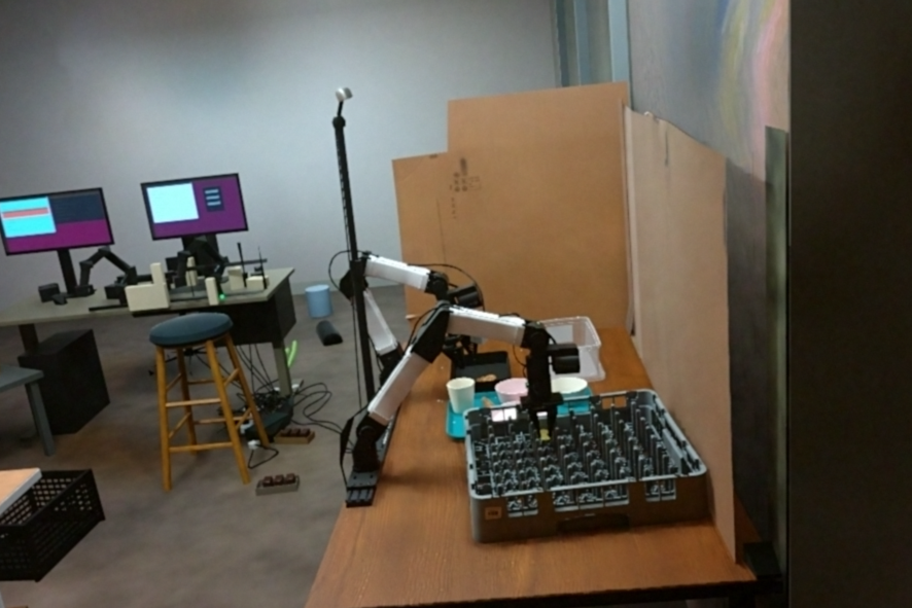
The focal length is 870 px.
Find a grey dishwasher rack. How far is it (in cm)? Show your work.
Position in the image: (536, 521)
Edge pixels: (468, 477), (694, 452)
Size in the image = √((694 - 468)² + (477 - 452)²) = 227 px
Physical size ≈ 50.2 cm
Depth = focal length · physical size / size in the image = 870 · 50.2 / 227 = 192.4 cm
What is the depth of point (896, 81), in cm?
132.2
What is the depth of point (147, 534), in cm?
359.3
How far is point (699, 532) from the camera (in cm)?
176.4
